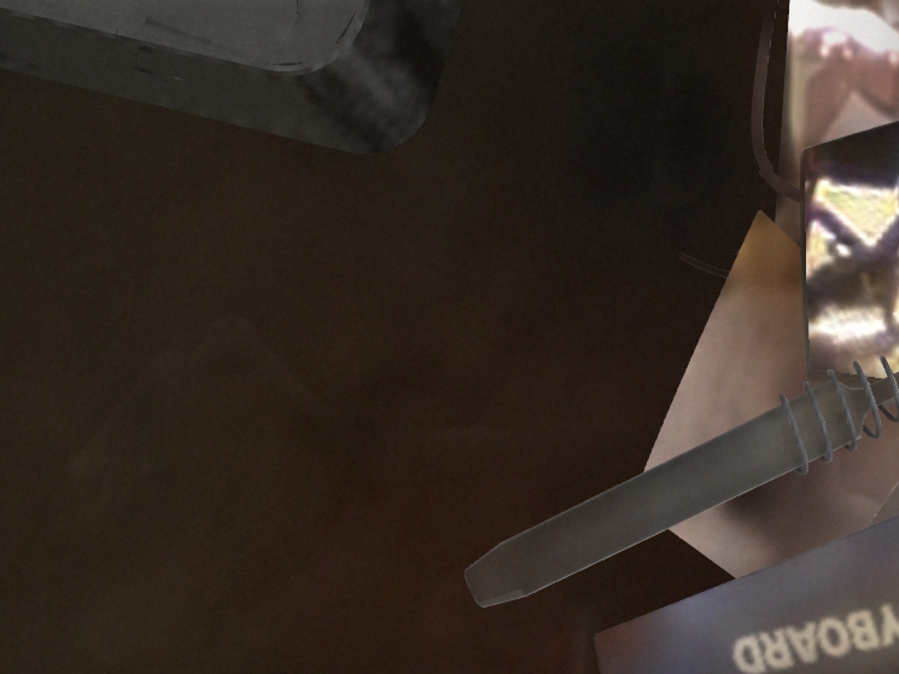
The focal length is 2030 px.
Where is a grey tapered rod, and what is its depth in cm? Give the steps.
Position in the image: (769, 445)
Opposite edges: (619, 484), (646, 539)
Size in pixels = sqrt((646 - 619)**2 + (539 - 484)**2) = 61 px
Real size ~ 1.7 cm
Distance = focal length * real size / size in pixels = 2030 * 1.7 / 61 = 56.6 cm
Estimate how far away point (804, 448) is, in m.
0.54
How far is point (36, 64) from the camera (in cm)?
142.2
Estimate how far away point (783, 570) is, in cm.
57.5
